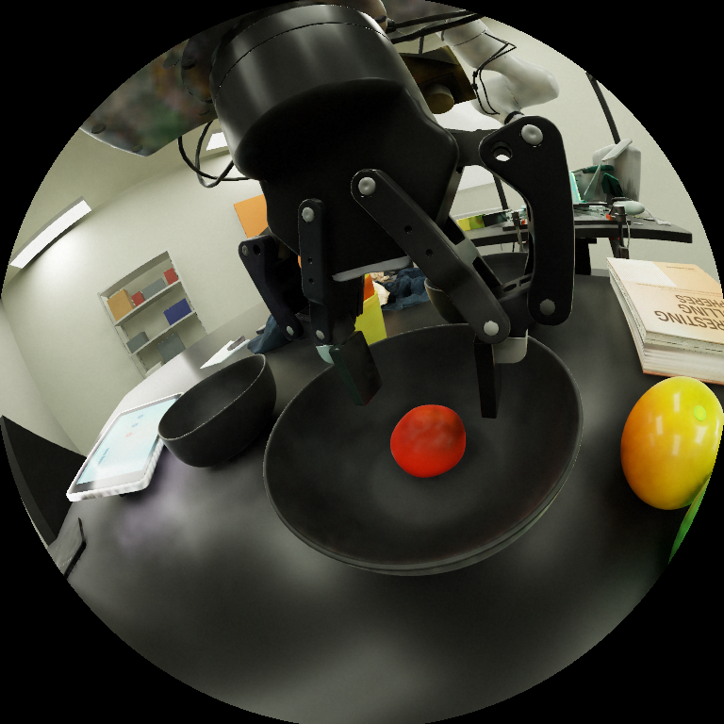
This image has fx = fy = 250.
Prompt: How far away does the black bowl at column 239, row 417 sit from the point where this was shot? Give it in mm.
Response: roughly 211 mm

Prompt: distance camera the white framed tablet at column 130, row 436
Give it in mm.
Response: roughly 275 mm

Prompt: From where the camera stands, is the red ball at column 430, row 453 or the spot at column 389, row 311 closer?
Response: the red ball at column 430, row 453

